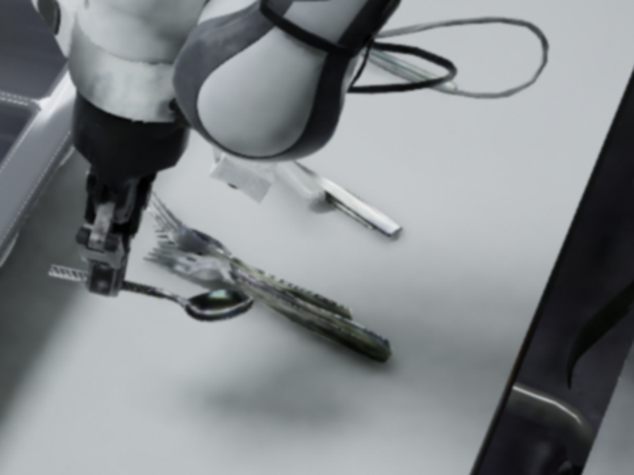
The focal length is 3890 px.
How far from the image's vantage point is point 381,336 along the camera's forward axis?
2639mm

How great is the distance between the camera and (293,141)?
223.4 centimetres

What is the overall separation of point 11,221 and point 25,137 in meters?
0.086

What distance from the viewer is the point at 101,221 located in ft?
7.909

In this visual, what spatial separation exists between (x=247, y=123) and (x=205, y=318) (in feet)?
0.994

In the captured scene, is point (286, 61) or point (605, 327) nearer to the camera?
point (286, 61)

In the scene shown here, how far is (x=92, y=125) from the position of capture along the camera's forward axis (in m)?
2.385

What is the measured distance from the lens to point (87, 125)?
238.9cm

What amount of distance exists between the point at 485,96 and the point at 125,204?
0.252m

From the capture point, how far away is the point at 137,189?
2.430 metres

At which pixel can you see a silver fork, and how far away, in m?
(214,265), 2.700 m

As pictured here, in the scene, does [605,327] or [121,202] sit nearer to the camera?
[121,202]

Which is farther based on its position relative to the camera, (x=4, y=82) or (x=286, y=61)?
(x=4, y=82)

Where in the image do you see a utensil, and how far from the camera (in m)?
(305,192), 2.750 m

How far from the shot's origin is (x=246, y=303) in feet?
8.211

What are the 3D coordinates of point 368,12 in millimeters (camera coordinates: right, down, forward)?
(29, -127, 2184)

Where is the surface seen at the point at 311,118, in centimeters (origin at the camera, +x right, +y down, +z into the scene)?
(-0.3, -6.8, 222.6)

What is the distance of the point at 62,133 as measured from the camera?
267.4cm

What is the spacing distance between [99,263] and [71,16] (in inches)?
6.82
